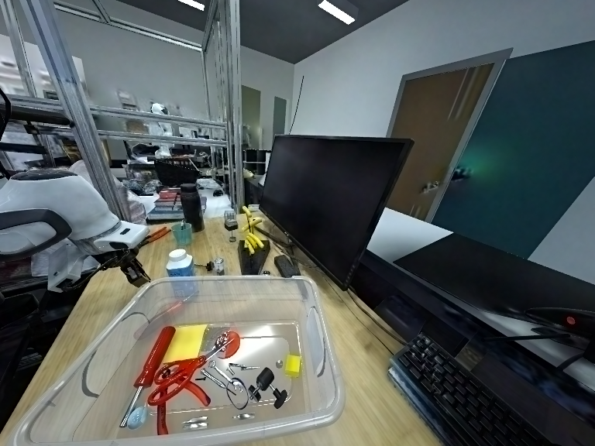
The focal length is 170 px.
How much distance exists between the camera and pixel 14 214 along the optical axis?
281 millimetres

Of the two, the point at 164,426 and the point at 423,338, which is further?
the point at 423,338

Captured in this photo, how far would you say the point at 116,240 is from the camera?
38.1 centimetres

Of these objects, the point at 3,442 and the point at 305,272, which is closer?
the point at 3,442

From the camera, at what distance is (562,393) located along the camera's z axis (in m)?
0.457

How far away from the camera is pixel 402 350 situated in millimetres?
403

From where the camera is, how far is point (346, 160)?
20.71 inches

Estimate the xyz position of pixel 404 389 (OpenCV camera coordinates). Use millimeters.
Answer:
(221, 344, 356)

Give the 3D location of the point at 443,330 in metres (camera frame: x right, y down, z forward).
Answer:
(1.161, 0.853, 1.366)

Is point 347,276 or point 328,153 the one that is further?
point 328,153

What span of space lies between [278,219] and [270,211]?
0.320ft

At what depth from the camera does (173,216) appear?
1.008 metres

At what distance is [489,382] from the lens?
107.4 cm

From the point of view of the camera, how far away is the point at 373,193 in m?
0.449

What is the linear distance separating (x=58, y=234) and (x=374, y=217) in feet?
2.141

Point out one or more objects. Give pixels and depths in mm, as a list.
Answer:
- clear container (84,396): 252 mm
- red nut driver (154,359): 353 mm
- yellow rectangle (177,348): 392 mm
- black monitor (337,172): 554 mm
- keyboard (470,409): 315 mm

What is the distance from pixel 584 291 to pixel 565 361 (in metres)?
0.567

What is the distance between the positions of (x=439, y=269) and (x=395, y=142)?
0.672m
